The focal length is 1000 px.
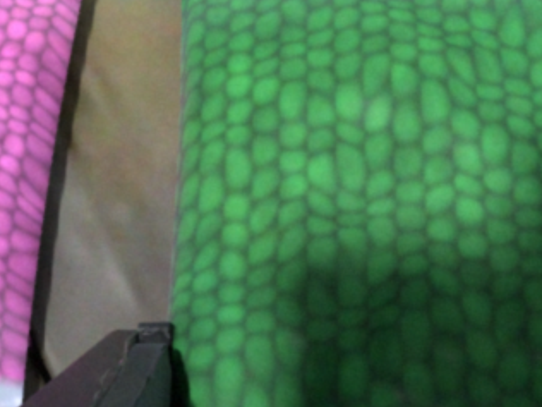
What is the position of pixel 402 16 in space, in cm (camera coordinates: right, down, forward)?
(1.2, -1.6, 8.9)

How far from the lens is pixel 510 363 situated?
74 millimetres

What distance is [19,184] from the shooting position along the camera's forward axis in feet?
0.44

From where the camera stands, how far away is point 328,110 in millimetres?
86

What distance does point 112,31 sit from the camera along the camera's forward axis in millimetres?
155

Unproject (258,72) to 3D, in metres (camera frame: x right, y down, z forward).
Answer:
(-0.001, -0.012, 0.089)

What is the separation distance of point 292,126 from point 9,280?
0.06 metres

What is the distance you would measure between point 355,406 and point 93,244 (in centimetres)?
7.5

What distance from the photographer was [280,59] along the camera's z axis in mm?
89

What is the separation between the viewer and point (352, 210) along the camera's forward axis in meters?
0.08

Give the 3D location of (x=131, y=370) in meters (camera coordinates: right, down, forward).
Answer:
(-0.010, 0.012, 0.072)

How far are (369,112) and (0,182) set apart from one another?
6.5 cm

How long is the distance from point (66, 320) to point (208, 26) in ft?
0.19

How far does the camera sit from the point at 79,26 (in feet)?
0.51

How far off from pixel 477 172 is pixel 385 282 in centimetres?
1.2

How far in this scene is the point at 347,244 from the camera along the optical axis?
7.9 cm

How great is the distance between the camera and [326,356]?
76 mm
